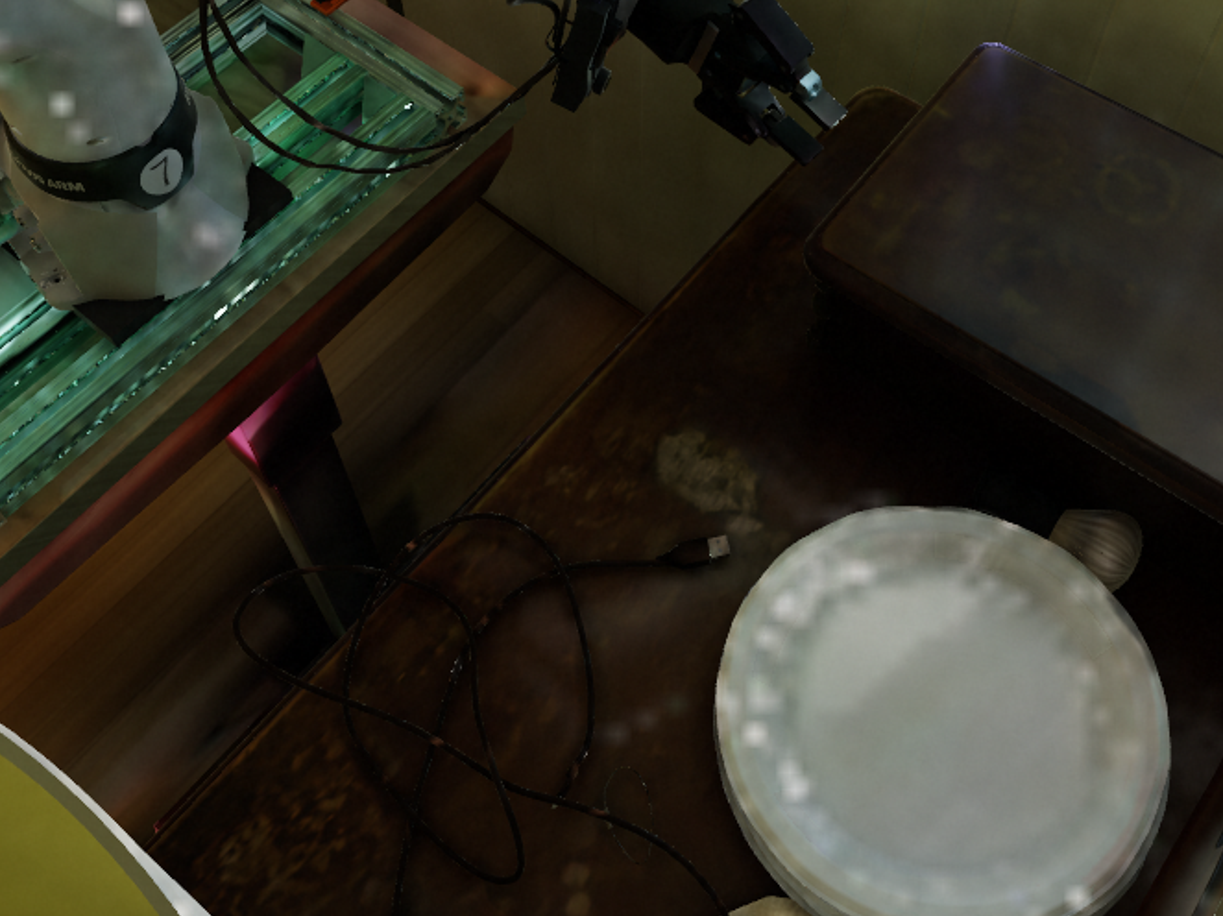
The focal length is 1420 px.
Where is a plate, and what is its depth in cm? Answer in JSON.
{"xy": [898, 682], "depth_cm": 84.9}
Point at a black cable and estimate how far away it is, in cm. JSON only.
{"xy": [699, 553], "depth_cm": 91.4}
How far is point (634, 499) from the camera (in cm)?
94.7
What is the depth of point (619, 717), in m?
0.864
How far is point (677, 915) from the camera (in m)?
0.799
